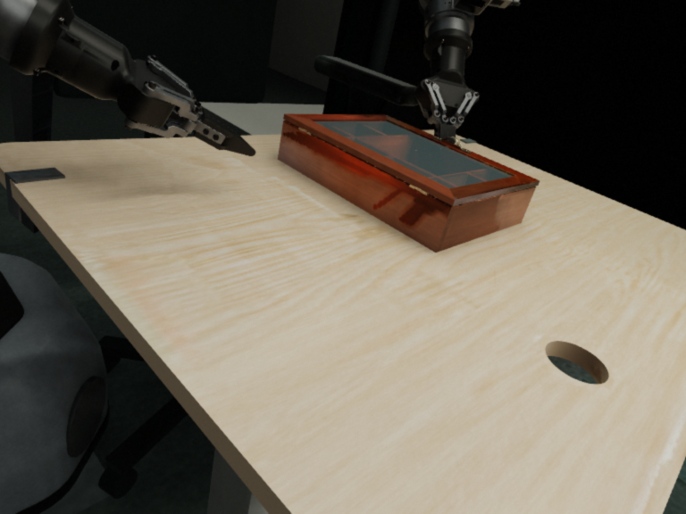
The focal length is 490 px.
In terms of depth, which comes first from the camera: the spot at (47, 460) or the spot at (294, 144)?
spot at (294, 144)
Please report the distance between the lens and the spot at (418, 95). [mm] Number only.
699
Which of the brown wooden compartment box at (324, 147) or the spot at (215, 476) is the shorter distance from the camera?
spot at (215, 476)
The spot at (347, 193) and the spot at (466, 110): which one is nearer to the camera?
spot at (347, 193)
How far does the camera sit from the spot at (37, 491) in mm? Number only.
804
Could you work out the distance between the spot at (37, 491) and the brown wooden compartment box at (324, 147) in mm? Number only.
723
